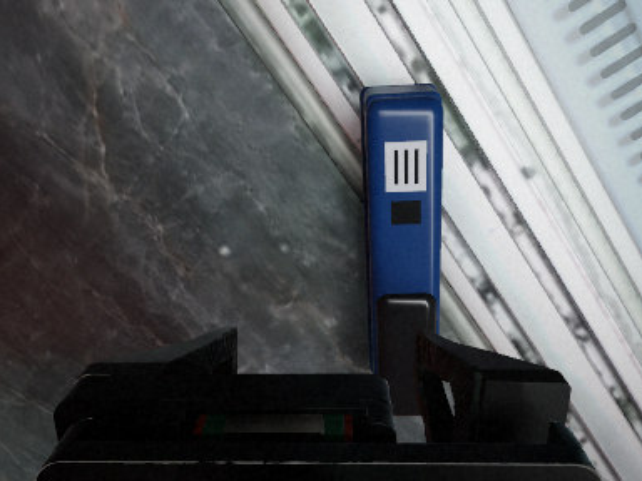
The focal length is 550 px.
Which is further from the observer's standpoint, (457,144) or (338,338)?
(338,338)

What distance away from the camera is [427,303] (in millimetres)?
233

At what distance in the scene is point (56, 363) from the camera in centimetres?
31.4

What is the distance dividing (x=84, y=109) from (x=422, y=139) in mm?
159

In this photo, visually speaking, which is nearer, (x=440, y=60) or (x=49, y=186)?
(x=440, y=60)

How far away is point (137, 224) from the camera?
0.913 feet

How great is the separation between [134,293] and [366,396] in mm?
211

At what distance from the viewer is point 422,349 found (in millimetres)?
185

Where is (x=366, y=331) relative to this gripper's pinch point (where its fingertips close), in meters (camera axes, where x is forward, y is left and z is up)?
(0.092, -0.023, -0.010)

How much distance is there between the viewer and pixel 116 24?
0.24 m

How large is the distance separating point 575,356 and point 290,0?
0.758 ft

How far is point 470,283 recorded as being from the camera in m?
0.28

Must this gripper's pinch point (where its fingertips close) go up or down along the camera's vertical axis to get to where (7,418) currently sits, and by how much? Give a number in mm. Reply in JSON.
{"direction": "down", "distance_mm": 67}

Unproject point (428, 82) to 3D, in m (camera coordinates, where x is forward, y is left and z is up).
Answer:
(0.248, -0.049, 0.072)

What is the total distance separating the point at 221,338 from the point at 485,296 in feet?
0.54

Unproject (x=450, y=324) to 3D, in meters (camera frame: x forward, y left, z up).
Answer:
(0.294, -0.070, -0.046)

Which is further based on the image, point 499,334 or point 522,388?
point 499,334

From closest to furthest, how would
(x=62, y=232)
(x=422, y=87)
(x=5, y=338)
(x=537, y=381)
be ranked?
(x=537, y=381), (x=422, y=87), (x=62, y=232), (x=5, y=338)

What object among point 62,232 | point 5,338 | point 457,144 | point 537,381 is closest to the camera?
point 537,381

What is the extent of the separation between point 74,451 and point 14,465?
30.4 centimetres

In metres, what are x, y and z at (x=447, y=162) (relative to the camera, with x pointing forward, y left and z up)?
(0.256, -0.060, 0.037)

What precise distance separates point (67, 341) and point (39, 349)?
0.061ft

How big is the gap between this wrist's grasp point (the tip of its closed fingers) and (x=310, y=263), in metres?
0.08

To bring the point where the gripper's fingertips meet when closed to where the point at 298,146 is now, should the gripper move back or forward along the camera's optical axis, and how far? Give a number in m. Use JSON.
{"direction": "forward", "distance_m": 0.056}

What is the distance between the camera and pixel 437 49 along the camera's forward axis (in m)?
0.24

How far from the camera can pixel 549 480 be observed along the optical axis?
97 mm

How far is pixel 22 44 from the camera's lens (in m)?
0.25
